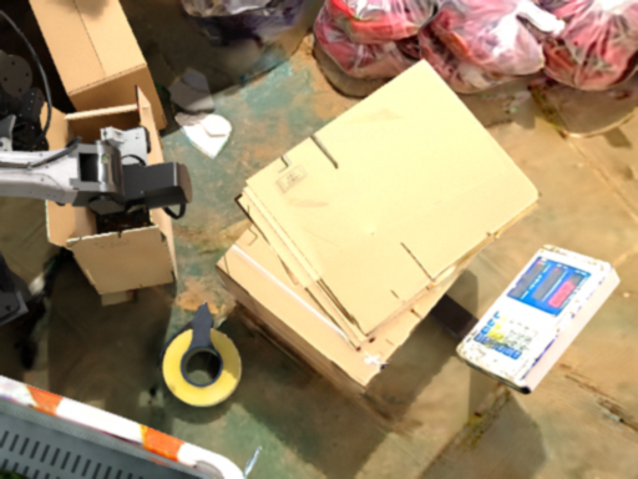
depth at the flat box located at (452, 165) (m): 1.42
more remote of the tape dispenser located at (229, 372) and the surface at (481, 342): tape dispenser located at (229, 372)
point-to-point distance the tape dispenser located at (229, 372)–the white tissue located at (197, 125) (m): 0.53
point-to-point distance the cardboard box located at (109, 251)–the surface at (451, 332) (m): 0.66
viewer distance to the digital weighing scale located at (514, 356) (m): 1.20
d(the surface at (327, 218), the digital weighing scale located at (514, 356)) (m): 0.39
